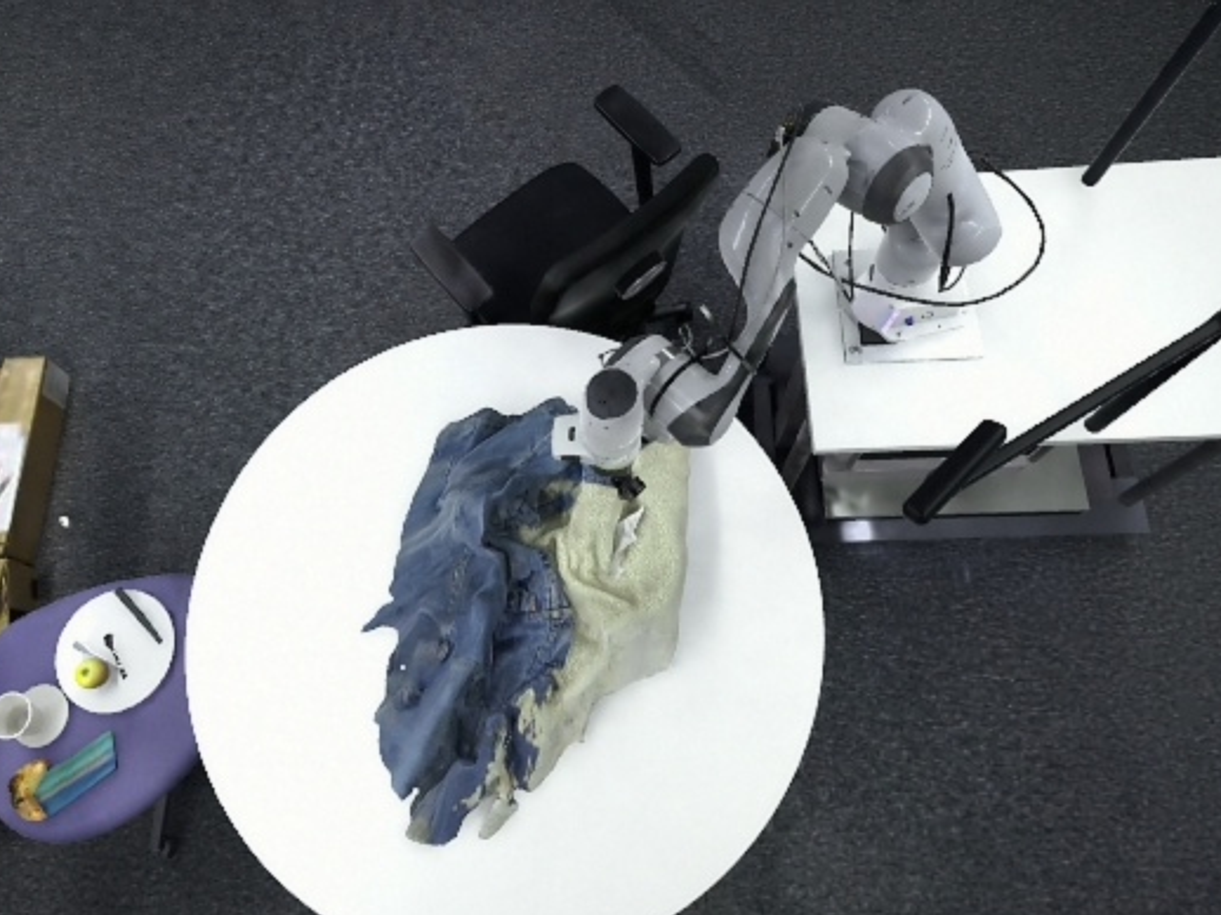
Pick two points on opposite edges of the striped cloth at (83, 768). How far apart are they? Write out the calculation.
Physical size ≈ 18.6 cm
Edge pixels: (38, 803), (115, 745)
Apparent size = sqrt((115 - 38)^2 + (803 - 745)^2) = 96 px
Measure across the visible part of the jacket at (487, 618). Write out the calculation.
Physical size ≈ 50.1 cm
Edge pixels: (391, 581), (643, 679)
Apparent size = sqrt((643 - 391)^2 + (679 - 581)^2) = 270 px
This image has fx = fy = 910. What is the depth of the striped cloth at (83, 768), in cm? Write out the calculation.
Depth = focal length * physical size / apparent size = 910 * 18.6 / 96 = 176.3 cm
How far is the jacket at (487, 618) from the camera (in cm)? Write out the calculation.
Depth = focal length * physical size / apparent size = 910 * 50.1 / 270 = 168.9 cm
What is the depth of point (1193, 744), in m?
2.183
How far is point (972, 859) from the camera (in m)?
2.143
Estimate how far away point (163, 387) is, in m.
2.786
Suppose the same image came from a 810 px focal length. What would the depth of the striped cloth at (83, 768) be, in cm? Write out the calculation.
Depth = focal length * physical size / apparent size = 810 * 18.6 / 96 = 156.9 cm
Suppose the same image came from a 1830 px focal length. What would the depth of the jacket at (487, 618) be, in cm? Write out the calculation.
Depth = focal length * physical size / apparent size = 1830 * 50.1 / 270 = 339.6 cm
